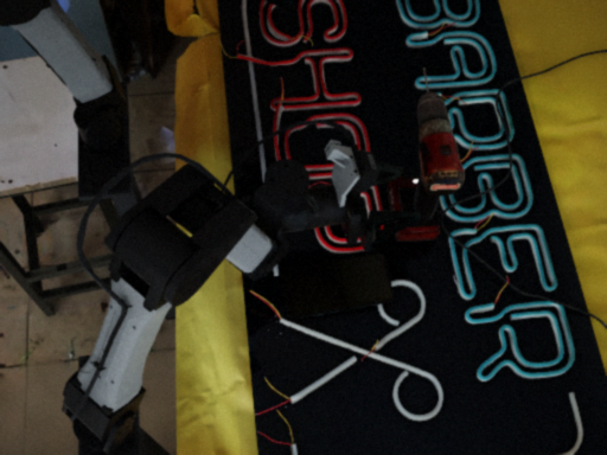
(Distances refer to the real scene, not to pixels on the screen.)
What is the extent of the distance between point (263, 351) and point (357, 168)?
306mm

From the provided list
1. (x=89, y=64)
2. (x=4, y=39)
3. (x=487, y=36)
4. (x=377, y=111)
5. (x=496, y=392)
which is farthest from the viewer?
(x=4, y=39)

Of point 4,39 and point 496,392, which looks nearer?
point 496,392

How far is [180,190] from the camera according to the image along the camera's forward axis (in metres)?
0.71

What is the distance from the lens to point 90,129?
104.1 centimetres

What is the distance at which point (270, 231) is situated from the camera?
93.8 cm

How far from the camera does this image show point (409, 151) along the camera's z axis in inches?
46.03

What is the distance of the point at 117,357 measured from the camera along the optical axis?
30.26 inches

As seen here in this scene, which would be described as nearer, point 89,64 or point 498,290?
point 89,64

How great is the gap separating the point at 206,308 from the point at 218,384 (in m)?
0.12

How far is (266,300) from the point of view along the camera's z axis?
101.0 centimetres

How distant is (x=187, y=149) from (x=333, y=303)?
0.37 m

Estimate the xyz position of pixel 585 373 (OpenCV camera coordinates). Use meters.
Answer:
(0.411, 0.214, 1.033)

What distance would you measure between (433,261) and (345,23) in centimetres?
46.4

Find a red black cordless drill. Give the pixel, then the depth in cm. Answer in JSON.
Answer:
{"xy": [441, 166], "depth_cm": 90.6}

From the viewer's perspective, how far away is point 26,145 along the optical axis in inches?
54.60

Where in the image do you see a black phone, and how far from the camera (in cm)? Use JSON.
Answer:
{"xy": [319, 295], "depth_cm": 104.8}

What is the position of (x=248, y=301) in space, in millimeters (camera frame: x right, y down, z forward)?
(-82, 110, 1050)

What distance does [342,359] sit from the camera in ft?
3.35
